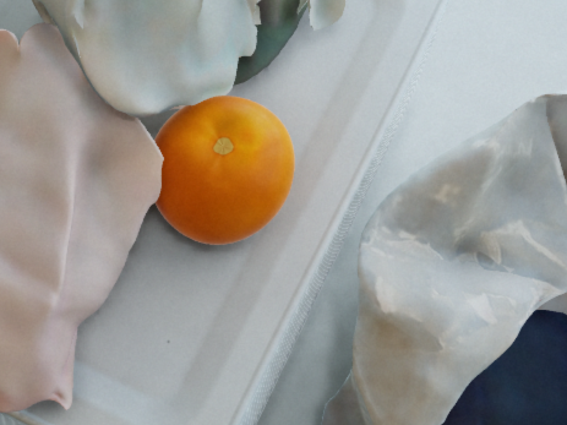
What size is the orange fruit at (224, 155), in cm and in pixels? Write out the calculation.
True size: about 7.8 cm
Opposite edges: (224, 95), (224, 244)
Apparent size = 244 - 95 = 149 px
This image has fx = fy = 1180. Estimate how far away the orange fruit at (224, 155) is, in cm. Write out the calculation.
Distance = focal length * true size / apparent size = 1180 * 7.8 / 149 = 61.8 cm
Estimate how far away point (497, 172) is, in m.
0.676
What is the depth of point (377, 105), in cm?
67.8
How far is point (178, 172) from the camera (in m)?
0.600
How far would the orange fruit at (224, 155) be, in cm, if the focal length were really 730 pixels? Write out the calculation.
Distance = focal length * true size / apparent size = 730 * 7.8 / 149 = 38.2 cm
